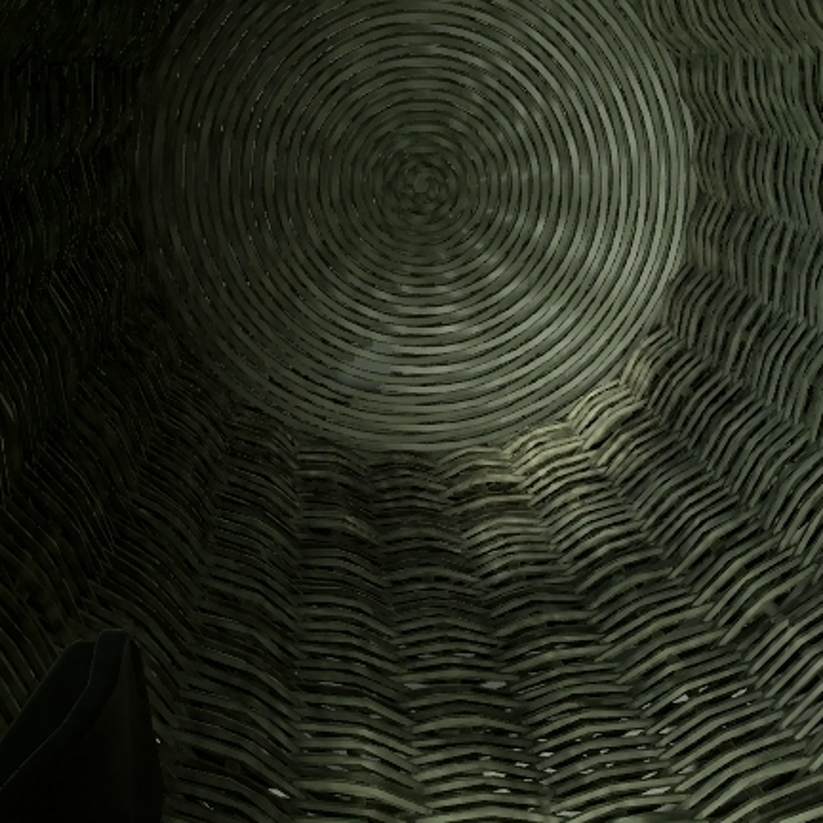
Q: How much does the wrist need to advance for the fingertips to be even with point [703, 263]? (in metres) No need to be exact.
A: 0.35 metres ahead.
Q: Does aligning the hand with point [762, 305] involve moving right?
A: yes
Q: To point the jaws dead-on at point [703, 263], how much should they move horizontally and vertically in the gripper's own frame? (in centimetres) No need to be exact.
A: The alignment correction needed for point [703, 263] in the gripper frame is 4 centimetres right and 6 centimetres down.
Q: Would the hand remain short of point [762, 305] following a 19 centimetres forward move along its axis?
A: yes
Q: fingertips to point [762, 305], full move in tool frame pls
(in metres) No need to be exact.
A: Go 0.05 metres right, 0.06 metres down and 0.31 metres forward.
